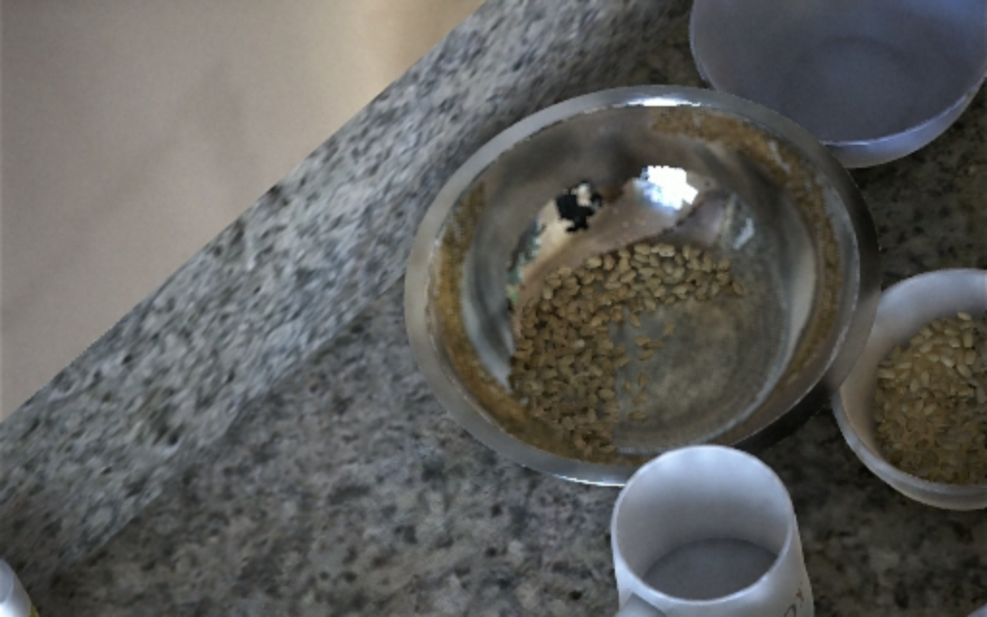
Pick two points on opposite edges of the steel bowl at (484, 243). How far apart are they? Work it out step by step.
Actual size ≈ 24.6 cm
Opposite edges: (407, 333), (876, 229)
Size in pixels = √((876 - 407)² + (333 - 229)²) = 480 px
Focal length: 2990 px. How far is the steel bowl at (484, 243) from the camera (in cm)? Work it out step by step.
Distance = focal length · actual size / size in pixels = 2990 · 24.6 / 480 = 153.2 cm
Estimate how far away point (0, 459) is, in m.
1.464
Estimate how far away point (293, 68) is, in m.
0.925
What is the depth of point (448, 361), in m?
1.538
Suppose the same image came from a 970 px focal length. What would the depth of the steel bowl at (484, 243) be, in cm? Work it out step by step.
Distance = focal length · actual size / size in pixels = 970 · 24.6 / 480 = 49.7 cm
